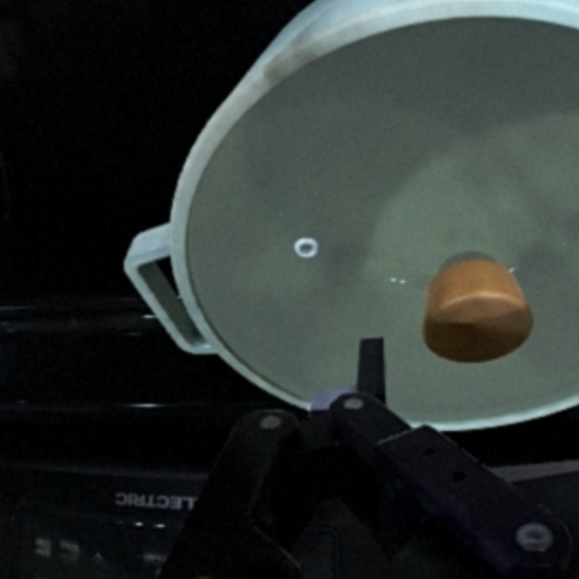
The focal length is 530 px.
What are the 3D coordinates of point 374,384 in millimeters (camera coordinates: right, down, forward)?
(21, 23, 128)

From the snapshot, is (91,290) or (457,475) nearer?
(457,475)

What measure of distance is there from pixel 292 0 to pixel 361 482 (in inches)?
9.07

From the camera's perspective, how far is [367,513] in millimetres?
110

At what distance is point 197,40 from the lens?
0.263m

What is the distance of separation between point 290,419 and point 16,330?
0.419m

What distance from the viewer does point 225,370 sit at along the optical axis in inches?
15.43

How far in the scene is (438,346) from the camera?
203 mm

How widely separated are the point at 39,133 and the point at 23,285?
0.526ft

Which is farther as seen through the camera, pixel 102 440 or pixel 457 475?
pixel 102 440

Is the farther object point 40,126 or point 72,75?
point 40,126

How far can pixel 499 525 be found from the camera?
6.6 centimetres

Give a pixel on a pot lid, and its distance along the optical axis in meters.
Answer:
[457,243], 0.190 meters

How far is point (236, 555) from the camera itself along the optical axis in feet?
0.246

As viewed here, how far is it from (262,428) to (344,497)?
28mm

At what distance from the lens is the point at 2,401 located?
40.5 cm

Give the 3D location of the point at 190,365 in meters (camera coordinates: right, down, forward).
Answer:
(-0.076, 0.057, 0.400)

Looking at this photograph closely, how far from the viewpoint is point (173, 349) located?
412 mm
